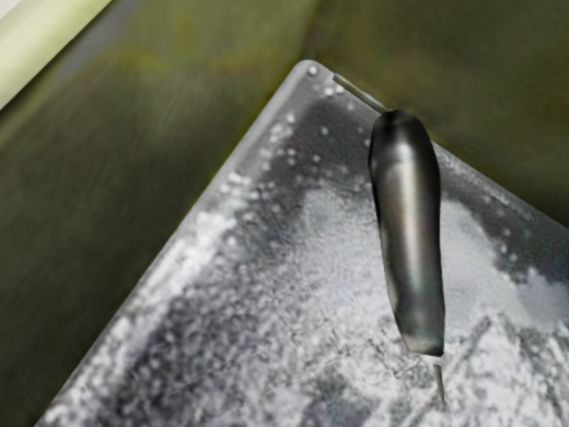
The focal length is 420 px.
point <544, 210> observed depth: 10in
point <262, 407> observed depth: 7in
the dark screwdriver @ <394, 194> observed depth: 9in
point <15, 124> observed depth: 3in
point <346, 324> observed depth: 8in
point <501, 241> observed depth: 10in
point <511, 331> camera depth: 9in
distance camera to point <276, 210>: 9in
